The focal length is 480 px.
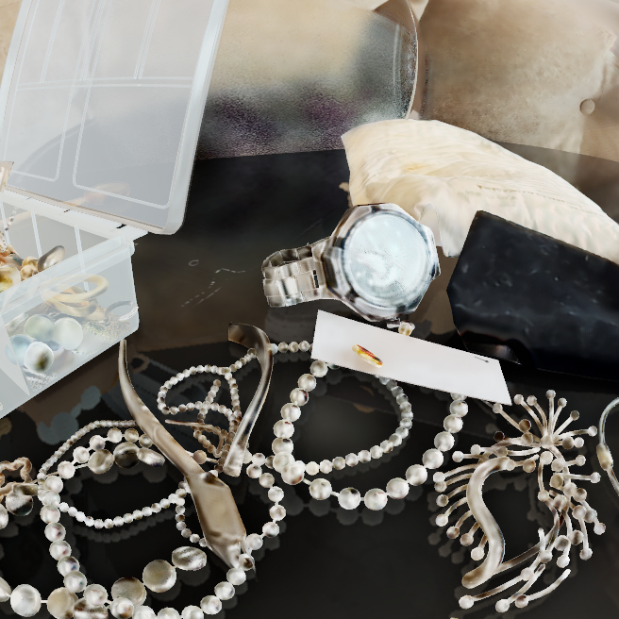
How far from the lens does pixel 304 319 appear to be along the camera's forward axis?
209 millimetres

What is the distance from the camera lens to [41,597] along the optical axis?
9.4 centimetres

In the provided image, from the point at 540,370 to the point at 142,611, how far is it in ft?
0.532

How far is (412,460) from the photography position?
14.1cm

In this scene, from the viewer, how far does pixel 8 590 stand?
91mm

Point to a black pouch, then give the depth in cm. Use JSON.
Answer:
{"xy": [560, 310], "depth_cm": 17.8}

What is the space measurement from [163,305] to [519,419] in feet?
0.521

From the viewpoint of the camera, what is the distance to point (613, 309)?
0.591 ft

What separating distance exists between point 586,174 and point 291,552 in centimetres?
50.5

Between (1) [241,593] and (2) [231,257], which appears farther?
(2) [231,257]

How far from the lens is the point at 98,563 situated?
106 millimetres

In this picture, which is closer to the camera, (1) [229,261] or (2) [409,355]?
(2) [409,355]

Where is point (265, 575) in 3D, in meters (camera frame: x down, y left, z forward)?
(0.067, 0.011, 0.108)

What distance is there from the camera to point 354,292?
0.626 feet

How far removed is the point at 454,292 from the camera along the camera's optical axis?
195mm

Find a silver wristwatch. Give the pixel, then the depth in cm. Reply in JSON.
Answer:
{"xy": [379, 265], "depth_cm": 19.4}

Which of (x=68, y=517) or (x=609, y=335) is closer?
(x=68, y=517)

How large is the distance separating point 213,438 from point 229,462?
0.022 m

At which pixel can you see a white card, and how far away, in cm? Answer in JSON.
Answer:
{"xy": [443, 376], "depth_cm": 16.3}

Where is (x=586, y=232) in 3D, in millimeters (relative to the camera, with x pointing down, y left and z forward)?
(-39, -147, 224)
